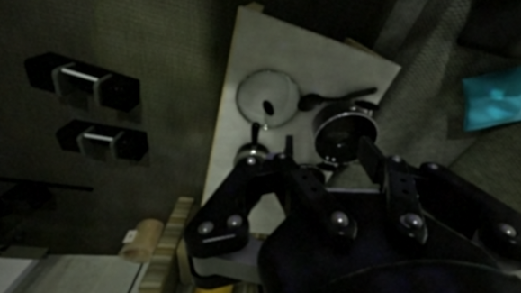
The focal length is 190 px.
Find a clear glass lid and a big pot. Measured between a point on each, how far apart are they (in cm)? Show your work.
Clear glass lid: pixel (278, 105), depth ≈ 67.0 cm
Big pot: pixel (344, 130), depth ≈ 78.2 cm
Gap in the image plane ≈ 27.3 cm
Depth gap = 78.2 - 67.0 = 11.2 cm
Straight-line distance = √(gap in the image plane² + depth gap²) = √(27.3² + 11.2²) = 29.5 cm
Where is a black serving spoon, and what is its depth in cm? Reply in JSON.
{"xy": [307, 102], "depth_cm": 69.5}
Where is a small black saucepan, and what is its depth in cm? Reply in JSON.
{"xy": [255, 129], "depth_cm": 63.6}
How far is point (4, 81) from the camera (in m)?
1.036
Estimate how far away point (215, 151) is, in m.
0.810
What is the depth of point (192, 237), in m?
0.068
